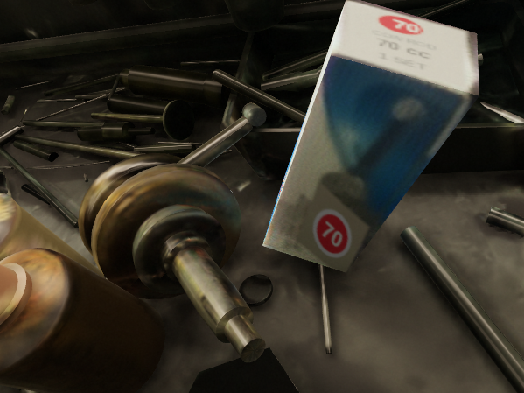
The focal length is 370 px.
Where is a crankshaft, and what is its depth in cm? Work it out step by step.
Position in the image: (147, 222)
Edge pixels: (79, 231), (240, 232)
Size in the image = sqrt((240 - 79)**2 + (232 - 231)**2) = 161 px
Actual size ~ 9.6 cm
Distance = focal length * actual size / size in the image = 370 * 9.6 / 161 = 22.1 cm
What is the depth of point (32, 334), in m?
0.15
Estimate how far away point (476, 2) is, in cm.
29.9
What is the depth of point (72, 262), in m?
0.17
